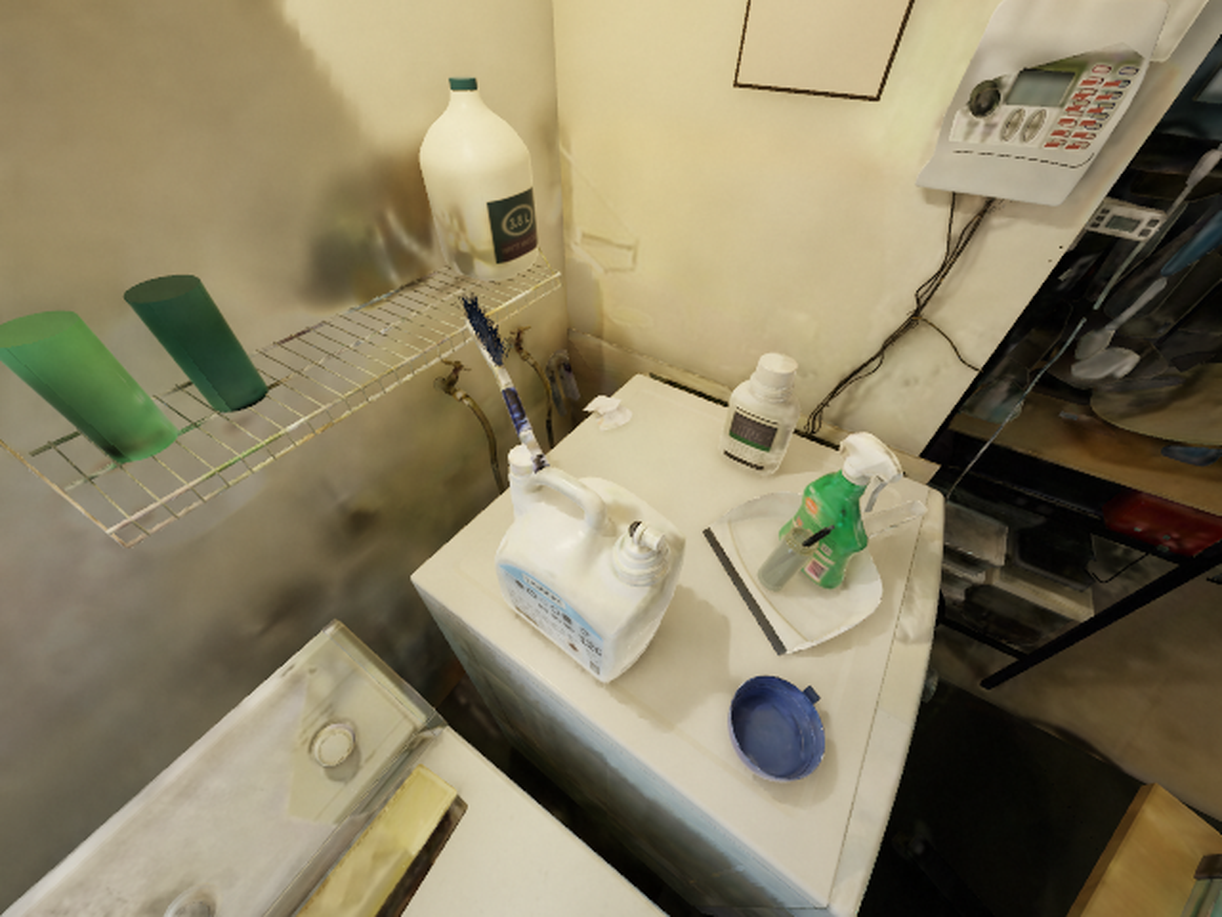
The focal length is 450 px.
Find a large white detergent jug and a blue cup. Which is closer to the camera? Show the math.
Large white detergent jug: pixel (571, 545), depth ≈ 50.5 cm
Blue cup: pixel (757, 715), depth ≈ 57.2 cm
Comparison: 50.5 < 57.2
Closer to the camera: large white detergent jug
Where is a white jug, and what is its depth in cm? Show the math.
Position in the image: (484, 178)
Edge pixels: (426, 190), (530, 165)
Size in the image = √((530 − 426)² + (190 − 165)²) = 107 px
Physical size ≈ 17.2 cm
Distance from the camera = focal length × physical size / size in the image = 450 × 17.2 / 107 = 72.3 cm
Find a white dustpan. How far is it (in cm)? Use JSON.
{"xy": [745, 539], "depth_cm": 76.1}
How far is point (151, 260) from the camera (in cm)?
51.3
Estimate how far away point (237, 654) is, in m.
0.80
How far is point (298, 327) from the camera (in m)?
0.68
